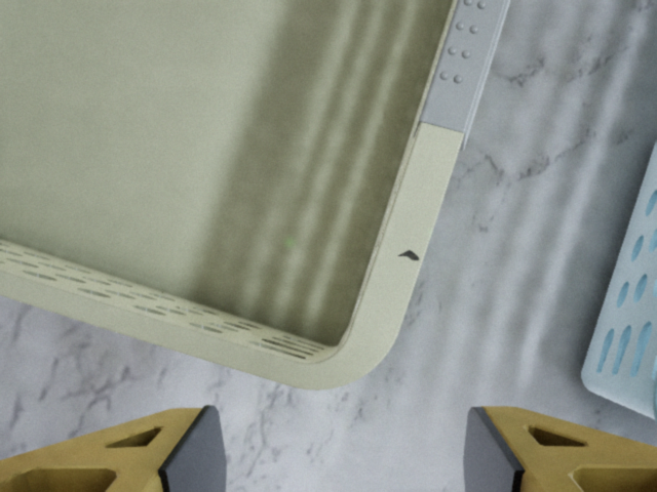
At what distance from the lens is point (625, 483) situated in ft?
0.228

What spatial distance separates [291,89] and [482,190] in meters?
0.078

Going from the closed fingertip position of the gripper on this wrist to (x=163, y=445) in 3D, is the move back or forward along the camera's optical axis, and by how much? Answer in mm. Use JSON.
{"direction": "back", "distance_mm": 21}

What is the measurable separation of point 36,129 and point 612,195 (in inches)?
8.26

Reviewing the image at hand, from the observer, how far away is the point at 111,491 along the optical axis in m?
0.065

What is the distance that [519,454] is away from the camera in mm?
72

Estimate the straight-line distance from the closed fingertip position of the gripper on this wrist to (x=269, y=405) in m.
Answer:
0.133

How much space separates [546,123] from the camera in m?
0.233

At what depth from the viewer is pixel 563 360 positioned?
8.63 inches

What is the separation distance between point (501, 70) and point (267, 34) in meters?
0.087

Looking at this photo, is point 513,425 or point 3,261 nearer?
point 513,425

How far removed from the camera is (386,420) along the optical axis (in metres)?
0.221

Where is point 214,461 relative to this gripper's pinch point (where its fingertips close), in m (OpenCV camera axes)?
(-0.018, 0.003, -0.008)

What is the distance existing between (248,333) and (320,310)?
52mm

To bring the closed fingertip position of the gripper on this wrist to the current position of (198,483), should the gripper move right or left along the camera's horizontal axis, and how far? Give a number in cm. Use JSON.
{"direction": "left", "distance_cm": 1.9}

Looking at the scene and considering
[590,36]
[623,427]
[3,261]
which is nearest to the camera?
[3,261]

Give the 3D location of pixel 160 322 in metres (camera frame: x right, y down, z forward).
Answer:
(-0.037, 0.017, 0.146)

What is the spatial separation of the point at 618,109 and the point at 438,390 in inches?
4.61

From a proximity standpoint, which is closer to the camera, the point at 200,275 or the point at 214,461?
the point at 214,461

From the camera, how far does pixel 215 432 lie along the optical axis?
3.53 inches

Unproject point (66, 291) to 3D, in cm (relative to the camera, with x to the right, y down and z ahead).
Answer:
(-6.0, 1.0, 14.9)

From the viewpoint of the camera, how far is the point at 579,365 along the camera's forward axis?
0.218m

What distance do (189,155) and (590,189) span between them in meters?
0.143

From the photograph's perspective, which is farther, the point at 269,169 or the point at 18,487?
the point at 269,169

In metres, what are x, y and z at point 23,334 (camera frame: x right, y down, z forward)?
(-0.110, 0.032, 0.237)

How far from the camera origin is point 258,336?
177 millimetres

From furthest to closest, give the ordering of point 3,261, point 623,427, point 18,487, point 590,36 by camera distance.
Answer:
point 590,36
point 623,427
point 3,261
point 18,487
